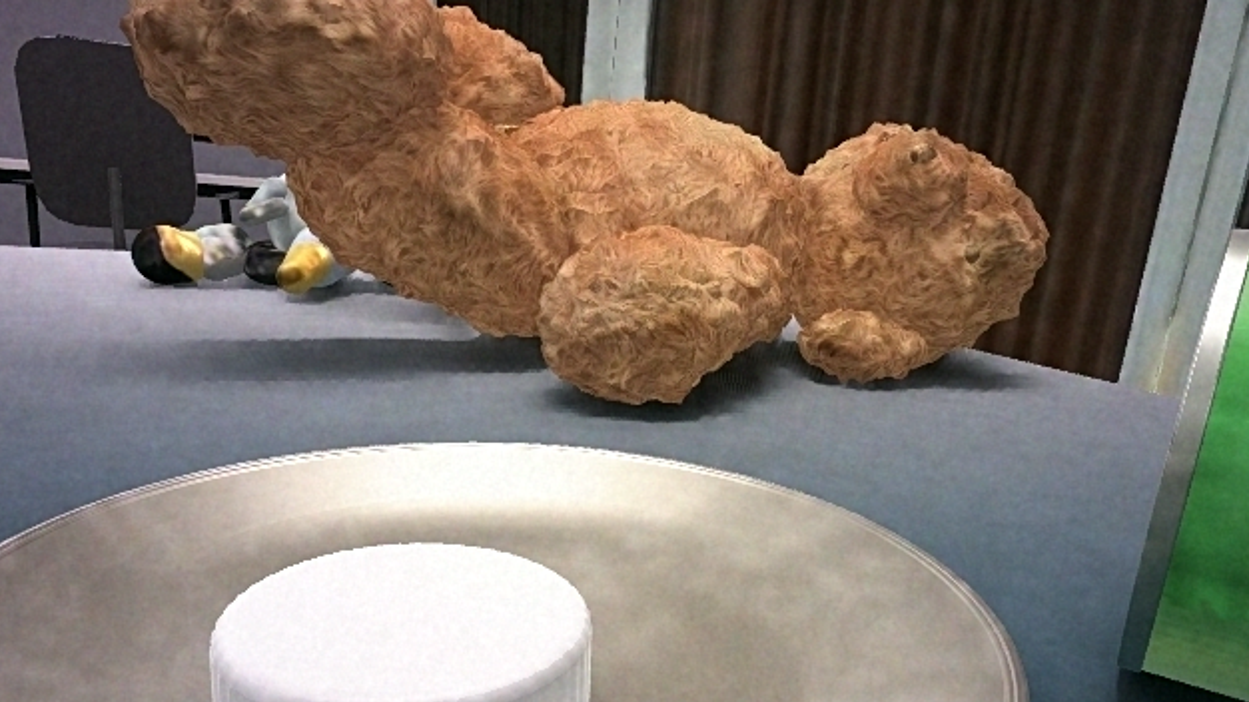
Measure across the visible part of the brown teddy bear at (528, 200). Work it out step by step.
Real size: about 29.7 cm
Endpoints: (163, 106), (995, 322)
Apparent size = sqrt((995 - 163)^2 + (322 - 106)^2) = 860 px
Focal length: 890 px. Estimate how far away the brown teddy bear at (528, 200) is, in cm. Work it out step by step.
Distance from the camera = focal length * real size / apparent size = 890 * 29.7 / 860 = 30.7 cm
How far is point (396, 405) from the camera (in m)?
0.258
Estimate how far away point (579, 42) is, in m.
0.827
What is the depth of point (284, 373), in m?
0.286
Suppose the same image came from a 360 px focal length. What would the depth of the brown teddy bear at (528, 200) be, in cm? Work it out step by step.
Distance from the camera = focal length * real size / apparent size = 360 * 29.7 / 860 = 12.4 cm
